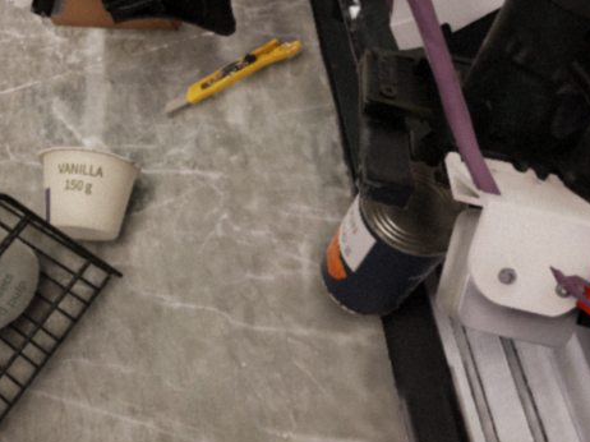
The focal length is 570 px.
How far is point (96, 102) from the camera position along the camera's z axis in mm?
630

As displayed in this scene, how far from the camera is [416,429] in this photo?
419mm

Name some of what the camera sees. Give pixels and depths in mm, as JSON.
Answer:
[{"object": "white vanilla yogurt cup", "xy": [98, 197], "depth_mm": 486}, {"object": "yellow box cutter", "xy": [197, 93], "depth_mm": 590}]

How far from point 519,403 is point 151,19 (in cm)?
54.2

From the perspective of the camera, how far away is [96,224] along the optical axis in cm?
48.5

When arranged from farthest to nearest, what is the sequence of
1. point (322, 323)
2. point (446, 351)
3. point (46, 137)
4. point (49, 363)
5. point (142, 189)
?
point (46, 137) > point (142, 189) > point (49, 363) > point (322, 323) > point (446, 351)

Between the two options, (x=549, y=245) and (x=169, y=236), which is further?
(x=169, y=236)

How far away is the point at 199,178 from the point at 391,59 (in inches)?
11.62

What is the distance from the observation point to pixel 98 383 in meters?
0.469

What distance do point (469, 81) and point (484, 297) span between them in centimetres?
10.5

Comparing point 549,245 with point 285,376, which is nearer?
point 549,245

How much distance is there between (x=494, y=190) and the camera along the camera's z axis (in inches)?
7.86

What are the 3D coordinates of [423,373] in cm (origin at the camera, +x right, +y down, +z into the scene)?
(9.7, 11.7, 43.7)

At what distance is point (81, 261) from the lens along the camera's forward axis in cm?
53.2

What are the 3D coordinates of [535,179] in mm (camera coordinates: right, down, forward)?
(97, -17, 236)

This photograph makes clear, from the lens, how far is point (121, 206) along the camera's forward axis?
0.510 metres

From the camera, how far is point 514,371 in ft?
1.375

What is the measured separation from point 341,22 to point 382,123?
39.8 centimetres
